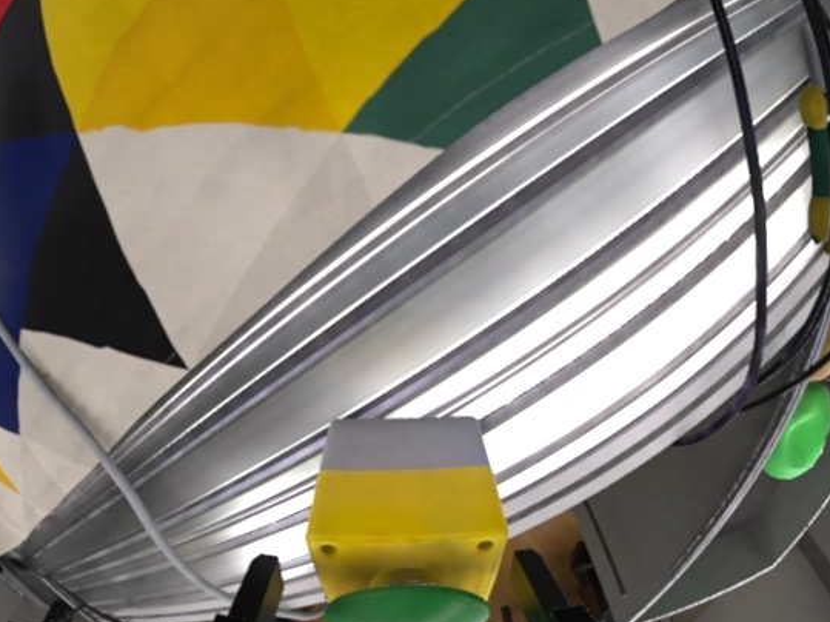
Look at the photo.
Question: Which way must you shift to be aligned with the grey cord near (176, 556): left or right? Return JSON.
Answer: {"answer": "left"}

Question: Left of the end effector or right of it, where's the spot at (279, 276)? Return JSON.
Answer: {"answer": "left"}

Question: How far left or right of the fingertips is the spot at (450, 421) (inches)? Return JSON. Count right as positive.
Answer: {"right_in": 1.0}

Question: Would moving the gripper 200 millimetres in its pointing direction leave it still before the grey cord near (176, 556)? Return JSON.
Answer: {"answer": false}

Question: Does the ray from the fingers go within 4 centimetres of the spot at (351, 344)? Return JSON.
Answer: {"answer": false}

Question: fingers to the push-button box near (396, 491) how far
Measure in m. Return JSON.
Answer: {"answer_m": 0.033}

